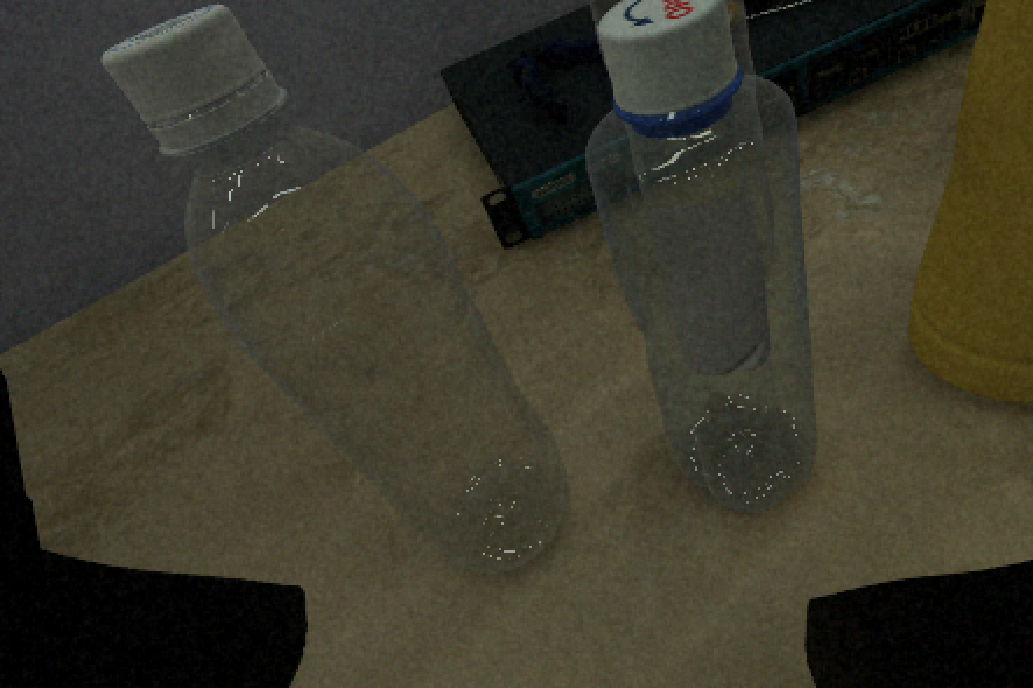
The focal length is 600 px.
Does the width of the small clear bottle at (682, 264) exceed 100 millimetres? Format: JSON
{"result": false}
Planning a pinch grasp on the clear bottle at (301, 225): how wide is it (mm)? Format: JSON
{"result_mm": 59}
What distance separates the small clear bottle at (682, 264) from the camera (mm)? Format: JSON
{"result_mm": 158}
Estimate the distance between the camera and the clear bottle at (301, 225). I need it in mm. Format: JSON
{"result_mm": 144}
